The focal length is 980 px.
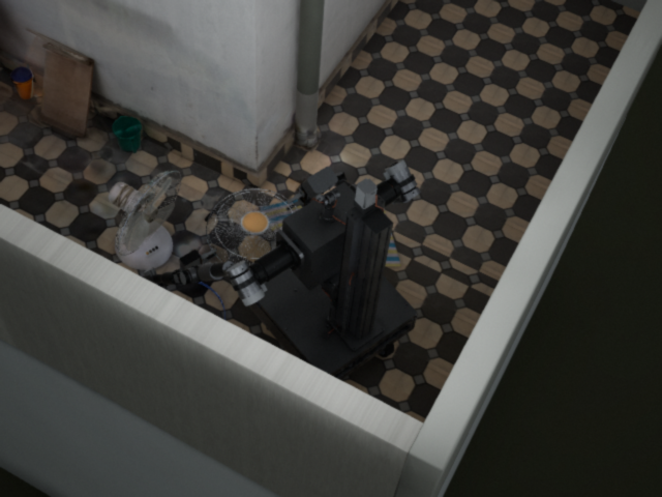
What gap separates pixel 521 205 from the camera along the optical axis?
16.133 feet

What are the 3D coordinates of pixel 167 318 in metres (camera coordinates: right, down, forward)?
(-0.588, 0.250, 3.529)

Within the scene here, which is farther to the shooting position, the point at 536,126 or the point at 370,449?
the point at 536,126

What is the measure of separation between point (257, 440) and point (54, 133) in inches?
80.44

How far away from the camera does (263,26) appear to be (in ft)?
13.312

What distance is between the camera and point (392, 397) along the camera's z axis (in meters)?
4.308

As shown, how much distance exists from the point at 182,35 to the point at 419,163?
4.662ft

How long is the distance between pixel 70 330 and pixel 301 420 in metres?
1.140

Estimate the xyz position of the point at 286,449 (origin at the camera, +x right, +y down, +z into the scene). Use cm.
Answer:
(-17.6, 78.9, 386.1)

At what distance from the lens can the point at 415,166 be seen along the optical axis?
501.6cm

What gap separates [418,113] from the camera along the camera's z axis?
5.210 m

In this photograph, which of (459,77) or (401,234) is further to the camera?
(459,77)

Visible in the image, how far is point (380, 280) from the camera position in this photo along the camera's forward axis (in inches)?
145.35

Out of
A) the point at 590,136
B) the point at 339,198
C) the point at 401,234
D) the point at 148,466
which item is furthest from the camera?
the point at 148,466

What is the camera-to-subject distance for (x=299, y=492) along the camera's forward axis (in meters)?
4.175

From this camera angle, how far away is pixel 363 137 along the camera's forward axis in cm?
510.1

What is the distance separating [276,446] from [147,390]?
653mm
